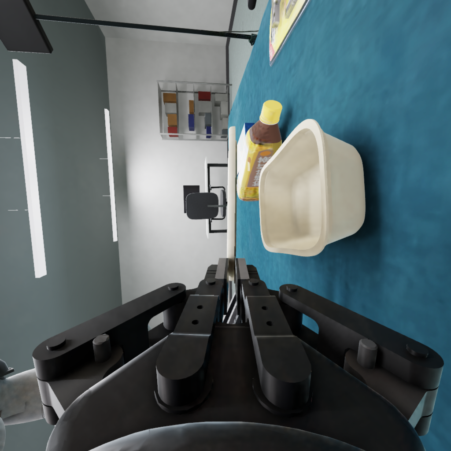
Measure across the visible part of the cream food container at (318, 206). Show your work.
Actual size ≈ 12.1 cm
Opposite edges: (308, 119), (314, 255)
Size in the image = √((314 − 308)² + (255 − 119)²) = 136 px
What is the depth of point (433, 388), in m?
0.06
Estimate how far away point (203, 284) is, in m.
0.11
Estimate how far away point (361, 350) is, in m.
0.07
